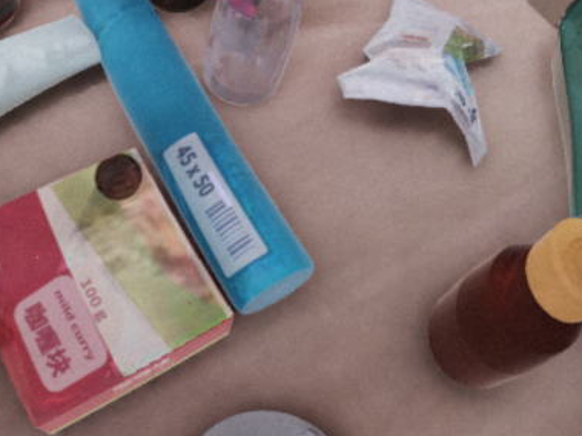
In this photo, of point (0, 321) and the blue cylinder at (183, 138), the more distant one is the blue cylinder at (183, 138).
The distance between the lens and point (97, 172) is 23.5cm.
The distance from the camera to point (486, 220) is 31.5cm.
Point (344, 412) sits 23.4cm from the camera.
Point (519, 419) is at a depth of 24.8cm.
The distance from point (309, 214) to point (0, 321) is 17.4cm.
